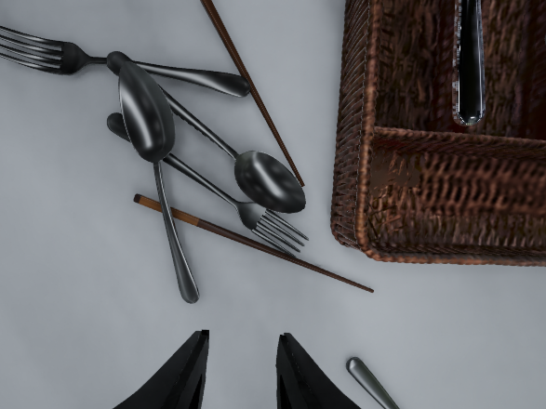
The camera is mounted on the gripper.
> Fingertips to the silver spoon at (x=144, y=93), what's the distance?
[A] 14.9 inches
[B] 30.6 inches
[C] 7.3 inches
[C] 7.3 inches
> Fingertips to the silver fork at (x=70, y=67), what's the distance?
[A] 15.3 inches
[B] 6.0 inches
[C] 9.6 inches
[C] 9.6 inches
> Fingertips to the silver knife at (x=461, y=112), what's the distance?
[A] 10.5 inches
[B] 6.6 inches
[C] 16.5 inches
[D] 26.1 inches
[B] 6.6 inches
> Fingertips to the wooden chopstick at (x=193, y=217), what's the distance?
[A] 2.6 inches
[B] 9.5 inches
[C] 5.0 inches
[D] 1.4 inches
[C] 5.0 inches
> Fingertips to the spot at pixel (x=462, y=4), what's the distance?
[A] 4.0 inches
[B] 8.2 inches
[B] 8.2 inches
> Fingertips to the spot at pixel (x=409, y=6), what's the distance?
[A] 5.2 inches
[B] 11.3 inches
[B] 11.3 inches
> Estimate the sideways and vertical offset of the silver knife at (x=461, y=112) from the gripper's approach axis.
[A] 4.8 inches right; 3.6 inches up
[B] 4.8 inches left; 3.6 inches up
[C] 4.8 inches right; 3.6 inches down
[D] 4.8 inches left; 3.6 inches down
[A] 4.8 inches right; 3.6 inches up
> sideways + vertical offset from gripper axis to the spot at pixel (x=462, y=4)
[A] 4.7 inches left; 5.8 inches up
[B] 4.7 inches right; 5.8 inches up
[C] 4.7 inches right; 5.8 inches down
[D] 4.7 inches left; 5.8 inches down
[B] 4.7 inches right; 5.8 inches up
